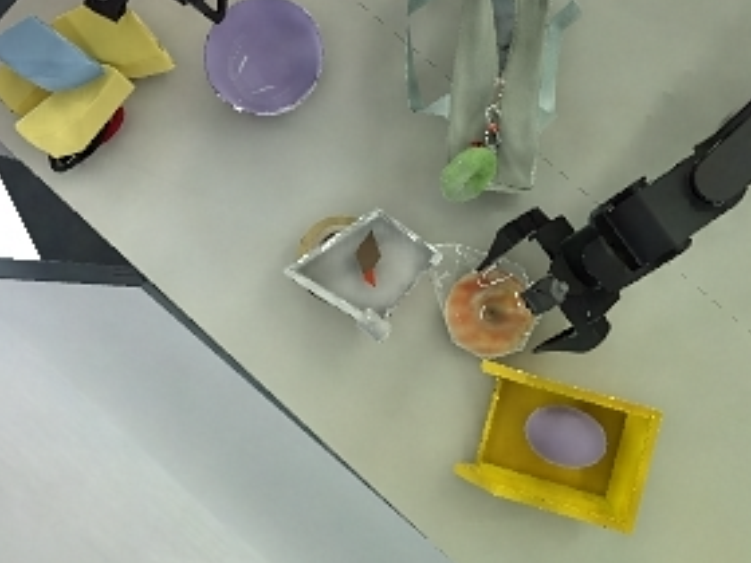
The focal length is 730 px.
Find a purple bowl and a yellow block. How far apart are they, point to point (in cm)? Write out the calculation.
Purple bowl: at (250, 49), depth ≈ 84.4 cm
Yellow block: at (76, 119), depth ≈ 77.6 cm
Difference in the image plane ≈ 19.6 cm
Depth difference = 84.4 - 77.6 = 6.8 cm
Straight-line distance = √(difference in the image plane² + depth difference²) = √(19.6² + 6.8²) = 20.7 cm
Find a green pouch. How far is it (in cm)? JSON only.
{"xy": [489, 132], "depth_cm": 65.5}
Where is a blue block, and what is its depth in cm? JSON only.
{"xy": [63, 71], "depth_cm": 75.0}
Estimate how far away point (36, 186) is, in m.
1.68
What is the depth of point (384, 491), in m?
0.81
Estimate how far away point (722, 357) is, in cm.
79.0
